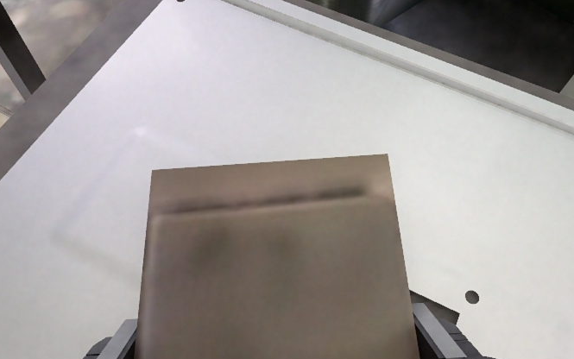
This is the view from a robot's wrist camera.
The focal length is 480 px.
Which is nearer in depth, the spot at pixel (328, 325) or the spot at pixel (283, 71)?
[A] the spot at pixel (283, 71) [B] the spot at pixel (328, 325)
[B] the spot at pixel (328, 325)

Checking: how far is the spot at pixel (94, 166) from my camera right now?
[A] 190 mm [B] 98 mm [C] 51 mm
[A] 190 mm

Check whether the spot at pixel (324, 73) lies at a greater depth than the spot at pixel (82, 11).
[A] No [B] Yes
[A] No

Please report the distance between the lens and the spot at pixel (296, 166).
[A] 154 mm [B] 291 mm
[A] 154 mm

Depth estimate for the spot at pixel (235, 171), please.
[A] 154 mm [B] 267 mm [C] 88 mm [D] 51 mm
[A] 154 mm

